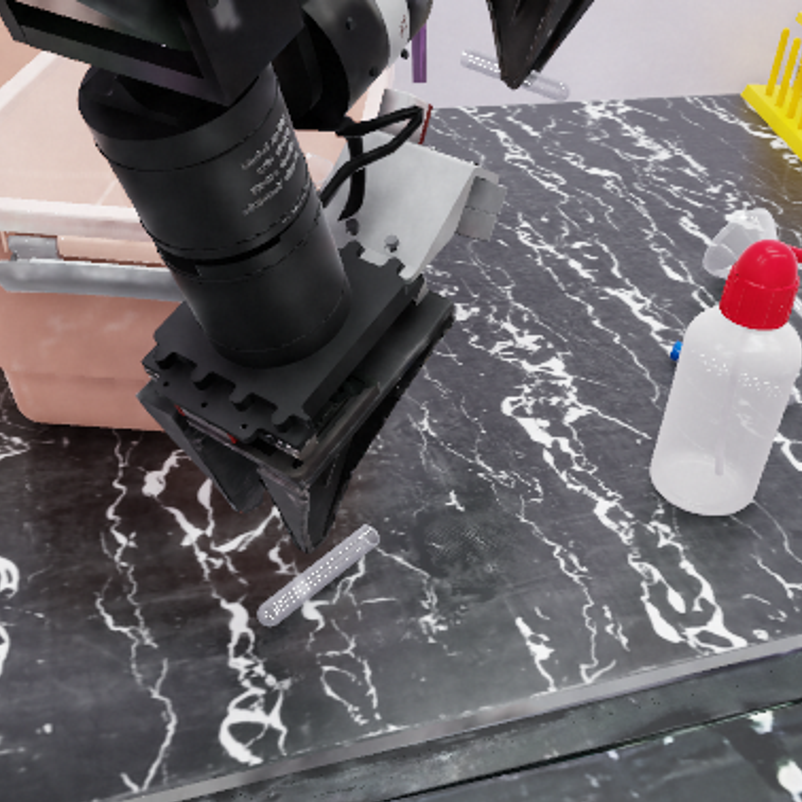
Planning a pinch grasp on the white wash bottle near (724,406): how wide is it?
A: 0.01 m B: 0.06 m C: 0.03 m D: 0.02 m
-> B
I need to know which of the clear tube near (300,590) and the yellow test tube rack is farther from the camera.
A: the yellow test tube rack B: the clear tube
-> A
